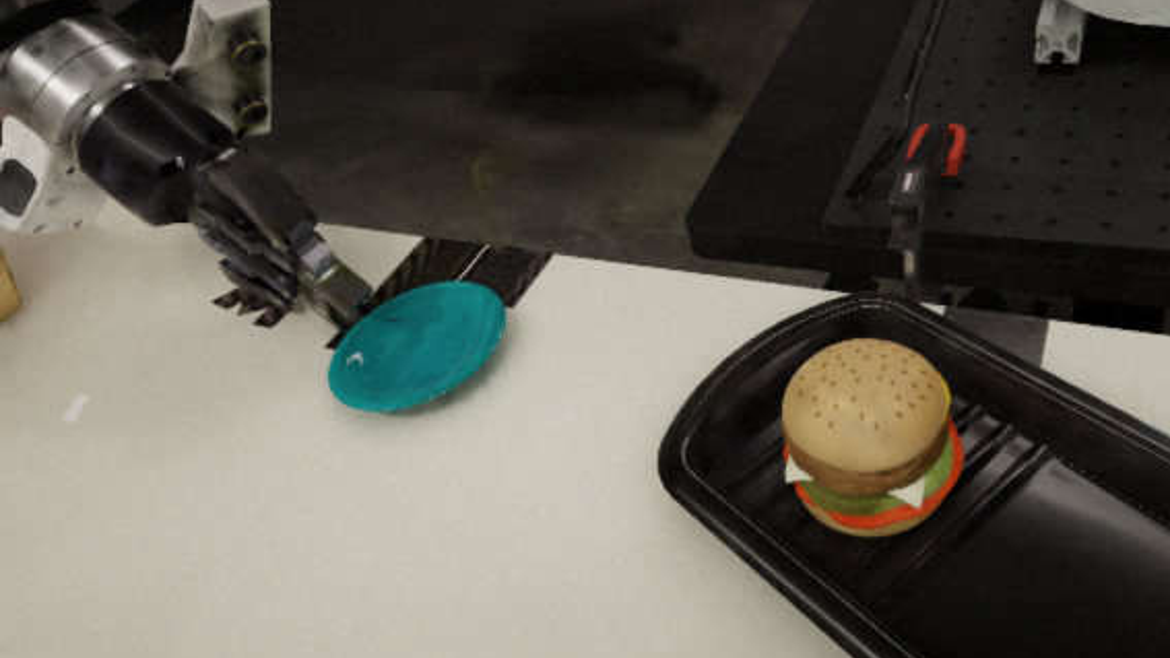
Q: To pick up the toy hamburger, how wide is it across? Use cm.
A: 7.8 centimeters.
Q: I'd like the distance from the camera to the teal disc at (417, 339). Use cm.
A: 56.4 centimeters.
